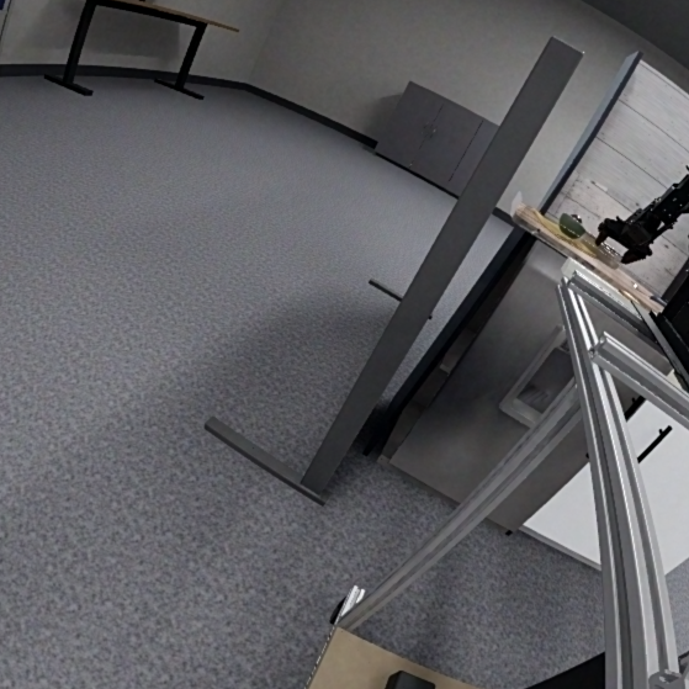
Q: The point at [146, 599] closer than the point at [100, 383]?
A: Yes.
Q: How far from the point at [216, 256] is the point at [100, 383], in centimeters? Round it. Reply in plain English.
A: Measured point to point, the point at [100, 383] and the point at [216, 256] are 69 cm apart.
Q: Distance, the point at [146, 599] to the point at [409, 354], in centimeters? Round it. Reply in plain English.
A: The straight-line distance between the point at [146, 599] and the point at [409, 354] is 106 cm.
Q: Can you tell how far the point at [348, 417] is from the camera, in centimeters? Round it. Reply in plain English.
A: Looking through the camera, the point at [348, 417] is about 70 cm away.
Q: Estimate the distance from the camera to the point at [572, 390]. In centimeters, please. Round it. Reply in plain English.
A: Along the camera's viewing axis, the point at [572, 390] is 29 cm out.
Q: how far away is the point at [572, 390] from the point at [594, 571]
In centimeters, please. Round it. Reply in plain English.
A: The real-world distance between the point at [594, 571] and the point at [572, 390] is approximately 94 cm.
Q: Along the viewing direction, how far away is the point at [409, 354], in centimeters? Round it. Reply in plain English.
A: The camera is separated from the point at [409, 354] by 140 cm.
